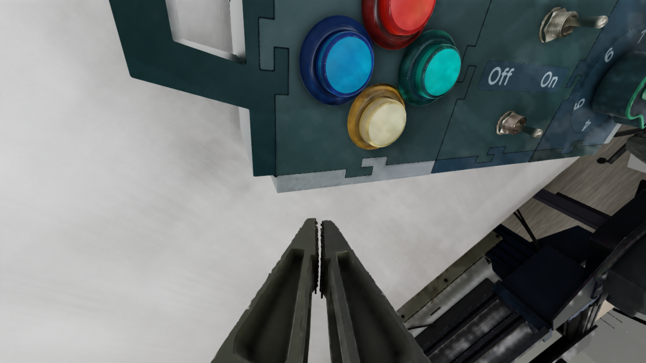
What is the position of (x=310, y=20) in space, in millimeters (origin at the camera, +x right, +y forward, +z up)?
(-5, 90, 60)

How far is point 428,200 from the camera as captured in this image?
31.5 cm

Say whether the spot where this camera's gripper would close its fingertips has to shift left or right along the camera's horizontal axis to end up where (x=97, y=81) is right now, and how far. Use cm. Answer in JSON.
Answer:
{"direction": "left", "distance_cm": 13.2}

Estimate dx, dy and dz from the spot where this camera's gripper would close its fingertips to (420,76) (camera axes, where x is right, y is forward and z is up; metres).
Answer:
(0.045, 0.004, 0.068)

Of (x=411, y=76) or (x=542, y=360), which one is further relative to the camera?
(x=542, y=360)

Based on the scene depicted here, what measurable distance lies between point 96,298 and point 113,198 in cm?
10.6

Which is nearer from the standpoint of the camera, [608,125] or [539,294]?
[608,125]

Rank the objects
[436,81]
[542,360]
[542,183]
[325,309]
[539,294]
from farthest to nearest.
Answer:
1. [542,360]
2. [539,294]
3. [542,183]
4. [325,309]
5. [436,81]

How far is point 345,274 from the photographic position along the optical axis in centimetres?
8.0

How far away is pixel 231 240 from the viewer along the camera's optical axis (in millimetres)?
234

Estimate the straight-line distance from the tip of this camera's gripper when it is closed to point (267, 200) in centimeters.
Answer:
13.2

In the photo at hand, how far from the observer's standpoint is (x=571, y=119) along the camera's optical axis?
18.4cm

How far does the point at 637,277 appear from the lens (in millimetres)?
310

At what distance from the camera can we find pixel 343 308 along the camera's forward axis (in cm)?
6.1

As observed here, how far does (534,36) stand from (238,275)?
0.989ft

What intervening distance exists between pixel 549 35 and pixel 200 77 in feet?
0.577

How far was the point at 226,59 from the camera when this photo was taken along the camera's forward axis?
8.6cm

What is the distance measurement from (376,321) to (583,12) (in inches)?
7.89

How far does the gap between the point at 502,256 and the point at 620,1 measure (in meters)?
0.556

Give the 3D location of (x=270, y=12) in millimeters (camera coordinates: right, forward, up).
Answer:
(-18, 84, 59)

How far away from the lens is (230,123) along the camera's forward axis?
0.595ft

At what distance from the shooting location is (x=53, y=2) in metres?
0.122

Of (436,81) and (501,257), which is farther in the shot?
(501,257)

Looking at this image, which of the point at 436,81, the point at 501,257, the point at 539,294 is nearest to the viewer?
the point at 436,81

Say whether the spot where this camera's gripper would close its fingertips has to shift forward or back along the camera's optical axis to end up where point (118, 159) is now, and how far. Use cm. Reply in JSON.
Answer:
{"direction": "forward", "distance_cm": 6.2}

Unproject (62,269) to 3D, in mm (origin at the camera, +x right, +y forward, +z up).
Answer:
(-204, 189, -69)
